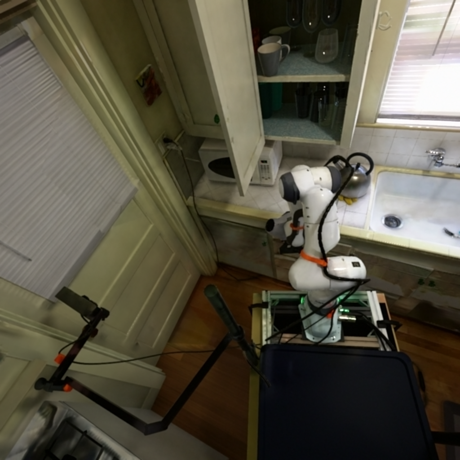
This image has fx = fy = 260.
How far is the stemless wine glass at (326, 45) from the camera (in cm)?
101.6
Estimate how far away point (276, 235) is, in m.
1.328
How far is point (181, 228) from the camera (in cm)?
181.9
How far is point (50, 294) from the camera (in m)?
1.115
